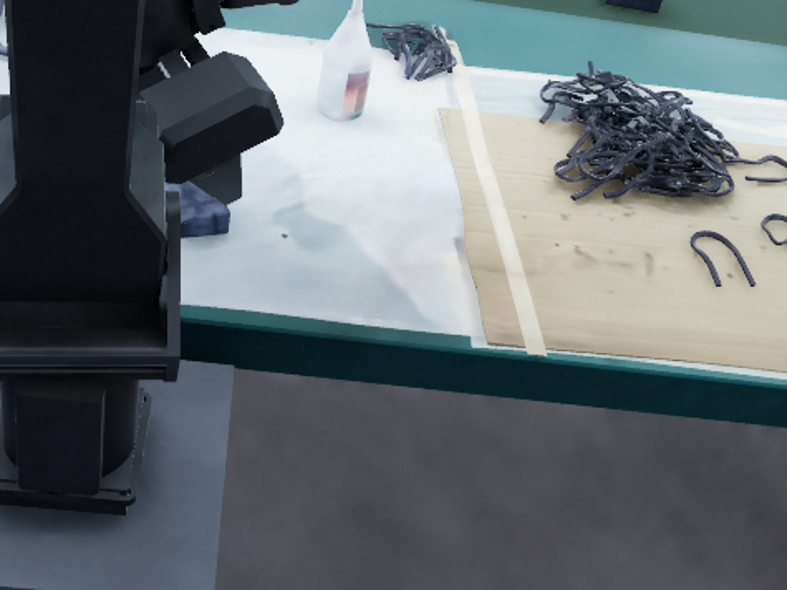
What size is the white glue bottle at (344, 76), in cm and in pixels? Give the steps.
Physical size: about 7.0 cm
Edges: (337, 120), (355, 14)
Size in the image = sqrt((355 - 337)^2 + (120 - 14)^2) = 108 px
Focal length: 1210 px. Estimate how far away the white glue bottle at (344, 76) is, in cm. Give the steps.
Depth = focal length * physical size / size in the image = 1210 * 7.0 / 108 = 78.4 cm
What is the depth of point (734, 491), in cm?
164.3
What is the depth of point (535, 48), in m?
0.906
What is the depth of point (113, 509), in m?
0.520
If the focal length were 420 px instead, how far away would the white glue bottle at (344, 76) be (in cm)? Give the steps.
Depth = focal length * physical size / size in the image = 420 * 7.0 / 108 = 27.2 cm
